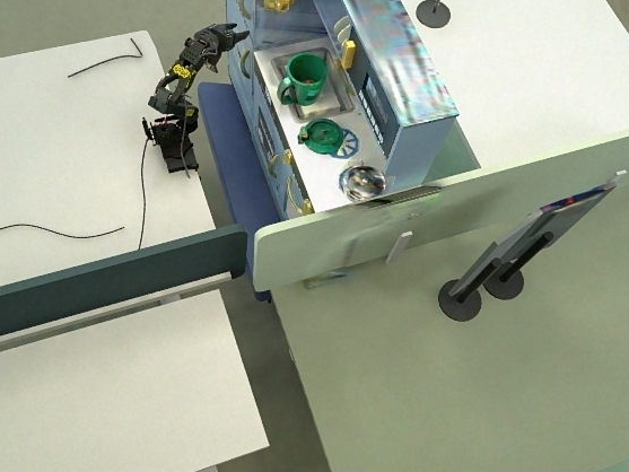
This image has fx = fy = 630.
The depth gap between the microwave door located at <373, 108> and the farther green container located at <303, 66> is 0.3 m.
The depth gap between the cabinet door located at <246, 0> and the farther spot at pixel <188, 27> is 1.2 m.
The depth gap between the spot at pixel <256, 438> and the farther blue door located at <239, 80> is 0.6 m.
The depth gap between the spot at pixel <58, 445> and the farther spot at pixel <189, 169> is 0.3 m.
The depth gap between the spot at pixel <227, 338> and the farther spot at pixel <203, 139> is 1.1 m.
